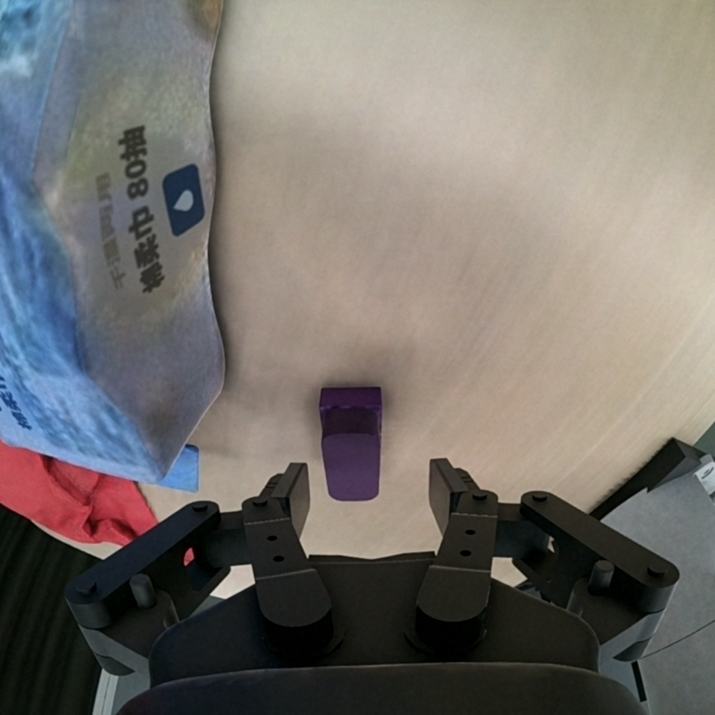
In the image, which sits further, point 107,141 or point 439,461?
point 439,461

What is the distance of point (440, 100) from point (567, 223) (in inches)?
3.05

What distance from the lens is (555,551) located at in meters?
0.31

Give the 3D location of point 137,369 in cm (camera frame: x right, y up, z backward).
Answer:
(-8.1, -0.4, -11.9)

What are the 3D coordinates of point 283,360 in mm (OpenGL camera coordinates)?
(-37, -2, -184)

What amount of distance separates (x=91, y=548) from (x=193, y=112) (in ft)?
1.79

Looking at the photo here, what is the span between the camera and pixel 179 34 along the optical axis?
0.07m

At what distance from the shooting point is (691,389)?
0.662ft

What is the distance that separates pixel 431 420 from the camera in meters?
0.21

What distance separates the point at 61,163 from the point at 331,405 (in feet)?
0.50

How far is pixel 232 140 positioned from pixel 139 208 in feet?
0.17

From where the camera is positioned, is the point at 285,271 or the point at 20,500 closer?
the point at 285,271

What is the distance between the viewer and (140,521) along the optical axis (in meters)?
0.29

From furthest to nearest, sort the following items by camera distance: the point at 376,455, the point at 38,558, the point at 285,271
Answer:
1. the point at 38,558
2. the point at 376,455
3. the point at 285,271

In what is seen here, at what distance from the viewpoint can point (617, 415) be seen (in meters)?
0.21

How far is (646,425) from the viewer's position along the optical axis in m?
0.22

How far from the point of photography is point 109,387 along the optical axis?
0.11 meters
